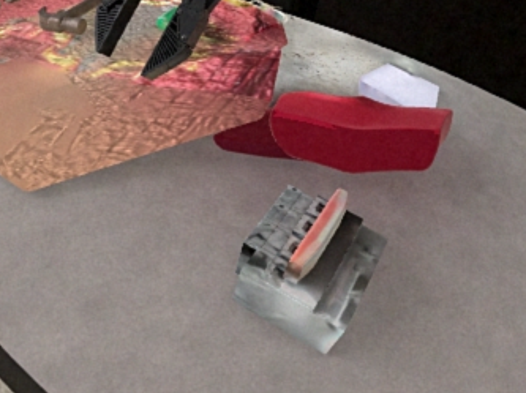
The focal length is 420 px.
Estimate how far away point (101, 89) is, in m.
0.492
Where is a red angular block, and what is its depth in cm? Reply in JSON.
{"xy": [337, 145], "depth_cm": 40.5}
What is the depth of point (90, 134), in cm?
42.8
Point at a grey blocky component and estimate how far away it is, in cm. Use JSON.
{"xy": [296, 280], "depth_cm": 28.9}
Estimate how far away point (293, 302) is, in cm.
29.1
